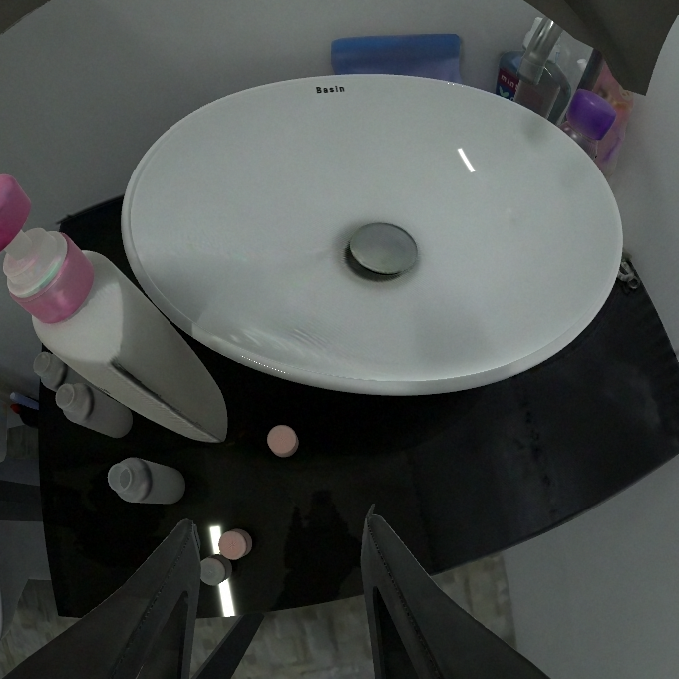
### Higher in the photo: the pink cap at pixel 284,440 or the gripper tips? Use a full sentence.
In the photo, the pink cap at pixel 284,440 appears higher than the gripper tips.

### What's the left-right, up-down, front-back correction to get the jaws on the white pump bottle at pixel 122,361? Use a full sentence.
The fingertips will meet the white pump bottle at pixel 122,361 after a gripper-frame move of 71 millimetres left, 19 millimetres up and 72 millimetres forward.

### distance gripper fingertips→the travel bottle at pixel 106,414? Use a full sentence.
The gap from the gripper tips to the travel bottle at pixel 106,414 is around 237 millimetres.

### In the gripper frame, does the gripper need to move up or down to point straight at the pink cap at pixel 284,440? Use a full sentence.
For pointing at the pink cap at pixel 284,440, the required vertical shift in the tool frame is down.

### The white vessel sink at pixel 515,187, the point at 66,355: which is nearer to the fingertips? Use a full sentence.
When the white vessel sink at pixel 515,187 and the point at 66,355 are compared by distance to the fingertips, the closer is the point at 66,355.

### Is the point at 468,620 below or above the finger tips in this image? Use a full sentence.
The point at 468,620 appears below the finger tips in the image.

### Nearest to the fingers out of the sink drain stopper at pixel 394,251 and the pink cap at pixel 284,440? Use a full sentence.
Between the pink cap at pixel 284,440 and the sink drain stopper at pixel 394,251, the end-of-arm tool is nearest to the pink cap.

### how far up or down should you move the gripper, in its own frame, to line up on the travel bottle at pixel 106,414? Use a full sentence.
The gripper's vertical error to the travel bottle at pixel 106,414, expressed in its own frame, is 74 millimetres down.

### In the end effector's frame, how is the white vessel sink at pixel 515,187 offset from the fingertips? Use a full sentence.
The hand-frame displacement from the fingertips to the white vessel sink at pixel 515,187 is 227 millimetres right, 113 millimetres up and 283 millimetres forward.

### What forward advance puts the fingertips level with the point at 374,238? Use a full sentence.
The fingertips would draw level with the point at 374,238 after a forward move of 300 millimetres.

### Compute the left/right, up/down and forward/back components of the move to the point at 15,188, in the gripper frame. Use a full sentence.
In the end effector's own frame, reaching the point at 15,188 takes a move of 92 millimetres left, 98 millimetres up and 46 millimetres forward.

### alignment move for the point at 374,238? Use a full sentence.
Lining the jaws up with the point at 374,238 requires a translation of 83 millimetres right and 42 millimetres up.

